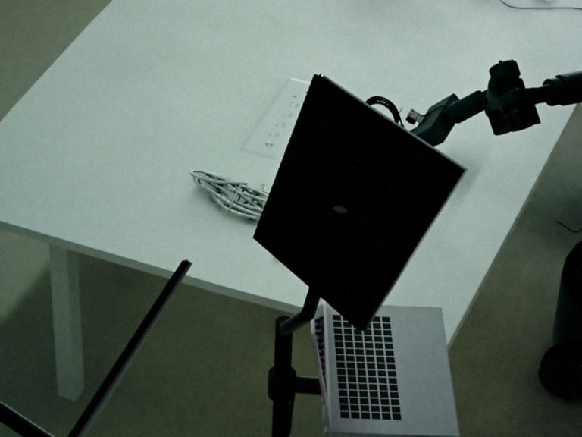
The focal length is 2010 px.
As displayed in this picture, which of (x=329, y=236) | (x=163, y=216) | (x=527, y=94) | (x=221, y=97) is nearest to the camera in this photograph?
(x=329, y=236)

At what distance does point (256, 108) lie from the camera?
473.6 centimetres

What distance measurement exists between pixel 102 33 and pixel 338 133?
5.700ft

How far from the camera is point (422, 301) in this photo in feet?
13.83

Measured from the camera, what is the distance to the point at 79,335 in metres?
4.92

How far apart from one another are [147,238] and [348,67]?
0.81 m

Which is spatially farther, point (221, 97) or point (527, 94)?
point (221, 97)

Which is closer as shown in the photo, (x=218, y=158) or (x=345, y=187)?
(x=345, y=187)

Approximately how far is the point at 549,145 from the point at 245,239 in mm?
789

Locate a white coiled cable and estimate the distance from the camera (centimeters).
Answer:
[257, 190], 442.5 centimeters

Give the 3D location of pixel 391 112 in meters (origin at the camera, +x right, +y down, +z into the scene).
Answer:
(0.226, -0.238, 4.513)

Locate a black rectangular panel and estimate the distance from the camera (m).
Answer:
(332, 186), 3.348 m

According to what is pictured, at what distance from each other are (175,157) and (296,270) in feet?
4.10

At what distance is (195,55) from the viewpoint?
490.0 centimetres

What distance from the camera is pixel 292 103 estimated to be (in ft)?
15.59

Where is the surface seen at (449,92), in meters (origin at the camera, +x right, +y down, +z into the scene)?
(0.381, -0.303, 4.811)

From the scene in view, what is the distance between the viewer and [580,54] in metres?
4.95

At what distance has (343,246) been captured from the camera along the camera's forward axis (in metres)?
3.33

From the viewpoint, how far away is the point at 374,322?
3882 millimetres
